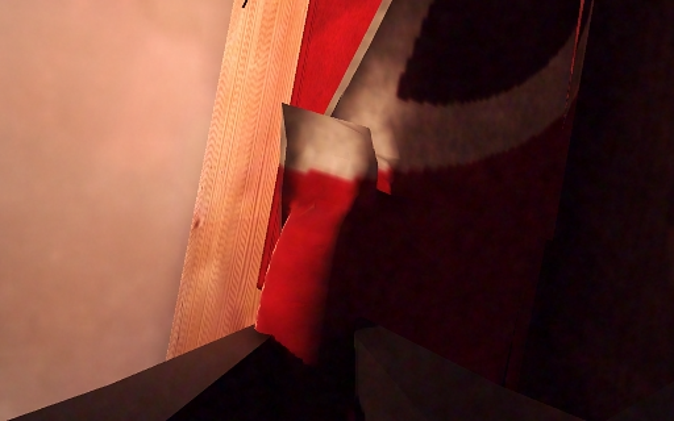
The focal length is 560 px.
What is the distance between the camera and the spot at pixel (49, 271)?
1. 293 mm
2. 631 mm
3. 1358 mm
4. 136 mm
2
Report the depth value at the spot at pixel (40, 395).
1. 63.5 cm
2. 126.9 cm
1
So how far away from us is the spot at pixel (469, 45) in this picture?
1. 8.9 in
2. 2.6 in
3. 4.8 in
3
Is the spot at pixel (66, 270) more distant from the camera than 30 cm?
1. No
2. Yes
2
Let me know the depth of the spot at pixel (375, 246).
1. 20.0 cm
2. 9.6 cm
2
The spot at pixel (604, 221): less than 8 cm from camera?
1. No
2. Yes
1
